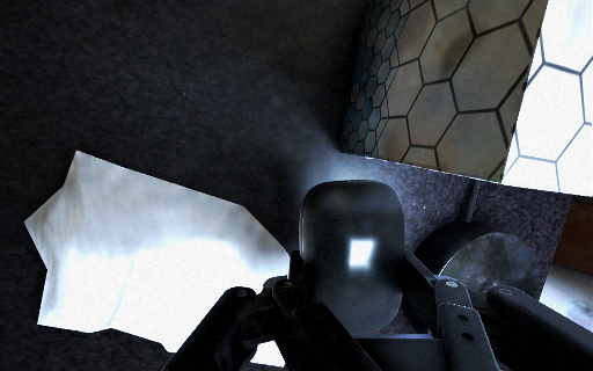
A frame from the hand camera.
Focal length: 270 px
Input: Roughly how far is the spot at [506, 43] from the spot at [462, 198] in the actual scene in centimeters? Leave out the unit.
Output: 18.6
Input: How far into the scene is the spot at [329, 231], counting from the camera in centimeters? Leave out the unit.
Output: 13.3
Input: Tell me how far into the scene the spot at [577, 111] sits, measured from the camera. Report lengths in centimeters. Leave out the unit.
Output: 8.4
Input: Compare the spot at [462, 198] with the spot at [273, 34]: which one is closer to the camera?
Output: spot at [273, 34]
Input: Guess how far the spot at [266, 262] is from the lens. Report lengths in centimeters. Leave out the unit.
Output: 19.7
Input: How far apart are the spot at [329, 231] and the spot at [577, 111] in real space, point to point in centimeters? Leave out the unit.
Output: 9.8
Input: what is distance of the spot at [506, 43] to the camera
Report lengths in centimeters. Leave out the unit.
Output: 8.5
